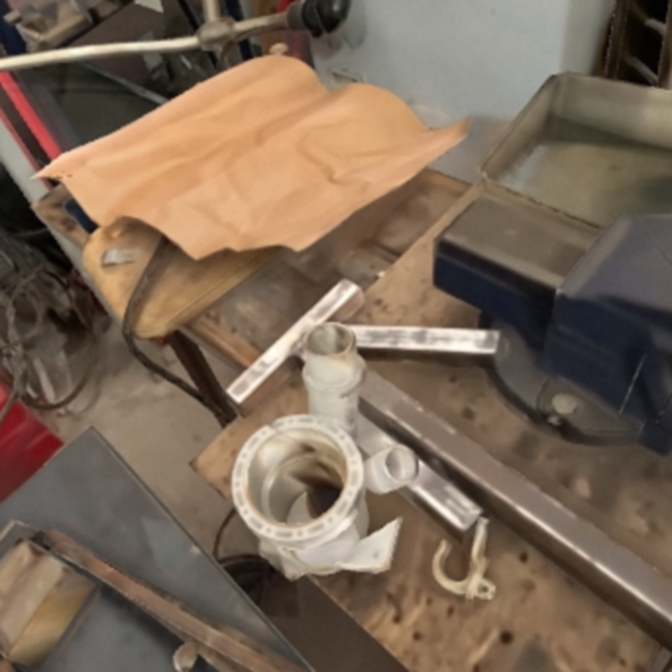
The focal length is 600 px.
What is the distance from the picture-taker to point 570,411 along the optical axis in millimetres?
389

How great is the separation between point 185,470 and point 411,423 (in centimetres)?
98.1

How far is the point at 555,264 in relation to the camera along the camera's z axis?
0.393 metres

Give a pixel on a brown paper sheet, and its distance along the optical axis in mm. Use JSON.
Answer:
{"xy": [281, 168], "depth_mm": 632}

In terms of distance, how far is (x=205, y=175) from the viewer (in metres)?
0.640

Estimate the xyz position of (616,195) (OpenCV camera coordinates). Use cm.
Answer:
(24.1, -12.2, 53.1)

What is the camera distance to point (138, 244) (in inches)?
23.81

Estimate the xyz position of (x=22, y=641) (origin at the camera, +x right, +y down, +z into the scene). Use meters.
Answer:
(-0.158, 0.154, 0.296)

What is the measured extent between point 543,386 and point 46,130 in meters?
1.157

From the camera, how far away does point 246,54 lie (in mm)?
1493

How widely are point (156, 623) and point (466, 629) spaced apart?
17.9cm

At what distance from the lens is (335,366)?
0.335 meters

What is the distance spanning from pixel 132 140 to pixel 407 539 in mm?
539

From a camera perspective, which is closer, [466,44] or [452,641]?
[452,641]

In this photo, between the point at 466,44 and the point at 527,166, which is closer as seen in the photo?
the point at 527,166

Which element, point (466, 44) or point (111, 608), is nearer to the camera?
point (111, 608)

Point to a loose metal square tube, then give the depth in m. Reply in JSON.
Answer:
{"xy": [450, 352], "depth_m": 0.428}

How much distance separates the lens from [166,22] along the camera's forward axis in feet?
5.315

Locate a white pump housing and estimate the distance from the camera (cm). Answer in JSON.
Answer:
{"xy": [293, 515], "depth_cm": 40.0}

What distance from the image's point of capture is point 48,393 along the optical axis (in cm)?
128.9
